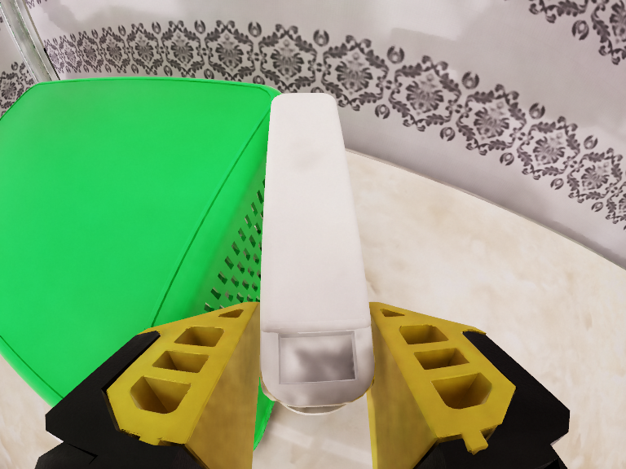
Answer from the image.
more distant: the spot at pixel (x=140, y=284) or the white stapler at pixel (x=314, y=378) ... spot at pixel (x=140, y=284)
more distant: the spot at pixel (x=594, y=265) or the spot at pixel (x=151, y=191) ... spot at pixel (x=594, y=265)
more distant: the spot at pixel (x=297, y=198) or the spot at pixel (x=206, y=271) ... spot at pixel (x=206, y=271)
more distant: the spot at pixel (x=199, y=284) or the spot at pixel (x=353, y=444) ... spot at pixel (x=353, y=444)
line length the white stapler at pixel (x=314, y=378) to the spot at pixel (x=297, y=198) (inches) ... 2.0
